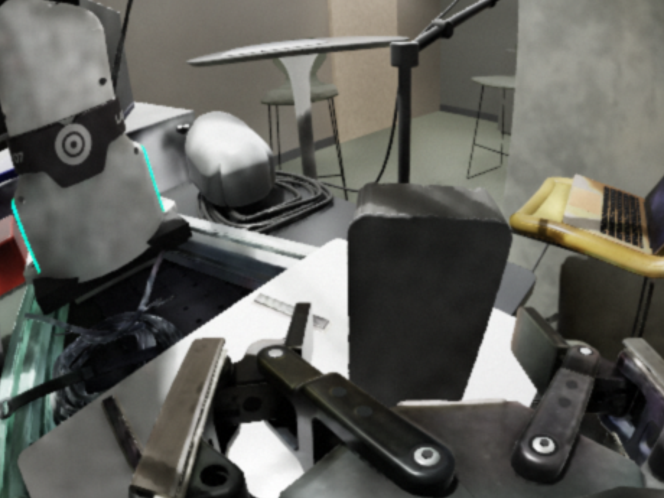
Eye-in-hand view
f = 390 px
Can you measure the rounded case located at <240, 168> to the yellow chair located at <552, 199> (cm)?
73.1

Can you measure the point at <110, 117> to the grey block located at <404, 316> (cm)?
30.2

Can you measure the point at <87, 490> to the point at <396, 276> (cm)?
19.3

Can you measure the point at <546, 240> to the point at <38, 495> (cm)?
82.5

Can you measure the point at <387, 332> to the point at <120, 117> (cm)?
31.3

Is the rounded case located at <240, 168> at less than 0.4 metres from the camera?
no

